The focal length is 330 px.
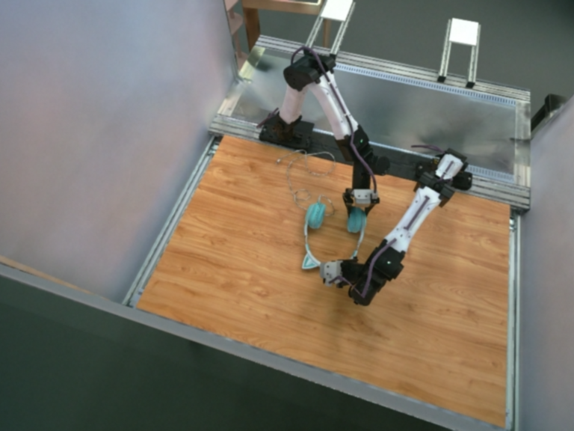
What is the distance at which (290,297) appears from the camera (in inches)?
40.80

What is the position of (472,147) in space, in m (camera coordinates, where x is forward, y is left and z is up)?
(1.255, -0.724, 0.263)

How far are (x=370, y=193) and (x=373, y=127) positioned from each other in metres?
0.487

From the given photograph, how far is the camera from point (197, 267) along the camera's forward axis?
109.4 cm

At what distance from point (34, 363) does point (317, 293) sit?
1588 mm

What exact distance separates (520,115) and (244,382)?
5.642 ft

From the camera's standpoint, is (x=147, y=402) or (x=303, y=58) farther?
(x=147, y=402)

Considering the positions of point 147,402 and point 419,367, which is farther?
point 147,402

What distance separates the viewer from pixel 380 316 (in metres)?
0.997

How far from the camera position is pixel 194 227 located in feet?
3.801

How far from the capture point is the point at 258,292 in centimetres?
104.7

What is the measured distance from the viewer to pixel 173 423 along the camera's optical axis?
1.559 meters

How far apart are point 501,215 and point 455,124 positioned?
16.32 inches

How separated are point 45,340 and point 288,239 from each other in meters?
1.500

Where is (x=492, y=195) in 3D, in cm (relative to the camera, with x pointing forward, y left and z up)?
(116.4, -74.3, 7.2)

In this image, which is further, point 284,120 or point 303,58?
point 284,120

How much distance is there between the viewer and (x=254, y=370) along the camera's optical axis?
64.66 inches

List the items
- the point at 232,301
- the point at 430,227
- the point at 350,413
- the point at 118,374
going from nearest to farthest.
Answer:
the point at 232,301, the point at 430,227, the point at 350,413, the point at 118,374

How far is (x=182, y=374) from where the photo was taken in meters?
1.650

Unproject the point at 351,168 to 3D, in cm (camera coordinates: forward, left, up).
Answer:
(124.0, -24.5, 17.7)

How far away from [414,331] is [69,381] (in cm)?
166.5

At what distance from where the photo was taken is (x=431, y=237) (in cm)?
110.3

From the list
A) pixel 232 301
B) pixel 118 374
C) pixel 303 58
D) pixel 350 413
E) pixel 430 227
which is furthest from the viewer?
pixel 118 374
